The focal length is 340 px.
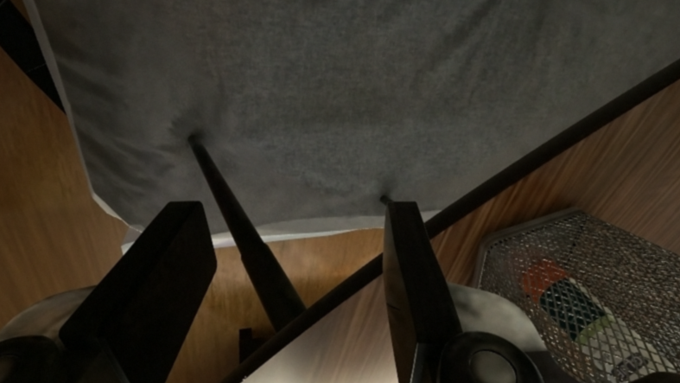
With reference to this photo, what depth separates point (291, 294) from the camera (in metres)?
0.308

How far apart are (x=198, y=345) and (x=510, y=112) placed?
62.82 inches

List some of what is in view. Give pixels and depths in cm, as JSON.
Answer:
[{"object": "wire mesh container", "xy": [505, 269], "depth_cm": 21.0}]

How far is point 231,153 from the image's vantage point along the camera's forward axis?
25.32 inches

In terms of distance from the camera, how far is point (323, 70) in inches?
24.34

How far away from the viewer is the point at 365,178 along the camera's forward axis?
0.759m

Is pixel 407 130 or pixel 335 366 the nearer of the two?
pixel 335 366

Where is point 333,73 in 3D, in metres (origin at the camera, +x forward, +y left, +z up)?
(0.625, 0.013, 0.214)

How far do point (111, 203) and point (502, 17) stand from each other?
0.835m

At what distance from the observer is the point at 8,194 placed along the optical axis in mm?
1036

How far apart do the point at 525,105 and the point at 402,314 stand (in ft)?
2.680

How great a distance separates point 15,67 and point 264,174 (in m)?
0.778

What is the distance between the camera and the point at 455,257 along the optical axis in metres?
0.191

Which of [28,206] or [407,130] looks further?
[28,206]

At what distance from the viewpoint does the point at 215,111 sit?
58.4cm

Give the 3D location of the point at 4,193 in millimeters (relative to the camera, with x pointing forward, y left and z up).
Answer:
(1032, 1018, -6)

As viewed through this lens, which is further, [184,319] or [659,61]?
[659,61]

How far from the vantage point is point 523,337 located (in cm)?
4.9
